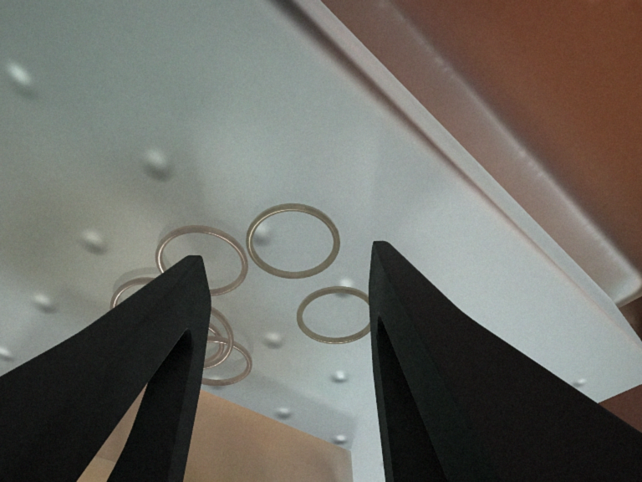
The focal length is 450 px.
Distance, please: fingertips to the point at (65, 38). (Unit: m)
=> roughly 0.056 m
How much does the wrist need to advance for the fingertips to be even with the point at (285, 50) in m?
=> roughly 0.007 m
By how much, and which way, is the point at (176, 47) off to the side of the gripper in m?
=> 0.016 m left
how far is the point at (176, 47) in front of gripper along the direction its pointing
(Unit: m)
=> roughly 0.007 m
